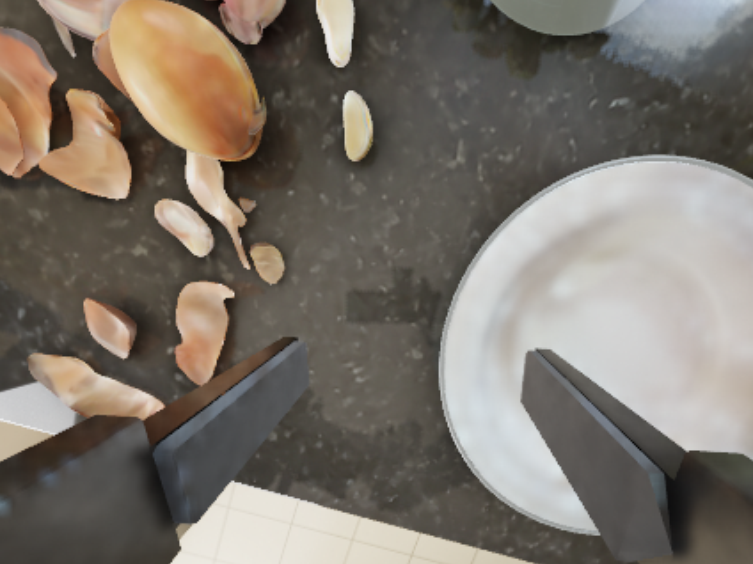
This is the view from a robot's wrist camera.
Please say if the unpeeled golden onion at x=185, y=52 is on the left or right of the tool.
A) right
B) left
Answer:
B
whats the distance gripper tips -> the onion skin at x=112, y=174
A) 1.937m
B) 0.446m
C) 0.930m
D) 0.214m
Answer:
D
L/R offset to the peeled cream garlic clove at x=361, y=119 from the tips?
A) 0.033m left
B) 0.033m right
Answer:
A
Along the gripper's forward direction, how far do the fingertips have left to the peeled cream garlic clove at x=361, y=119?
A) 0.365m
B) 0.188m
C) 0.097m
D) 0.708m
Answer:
C
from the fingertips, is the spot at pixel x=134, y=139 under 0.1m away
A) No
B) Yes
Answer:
A
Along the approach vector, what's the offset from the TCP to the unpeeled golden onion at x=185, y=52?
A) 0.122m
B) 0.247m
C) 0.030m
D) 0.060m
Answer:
D
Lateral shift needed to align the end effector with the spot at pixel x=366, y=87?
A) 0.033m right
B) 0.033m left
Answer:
B
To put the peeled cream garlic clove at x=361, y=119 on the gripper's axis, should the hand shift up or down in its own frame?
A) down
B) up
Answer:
B
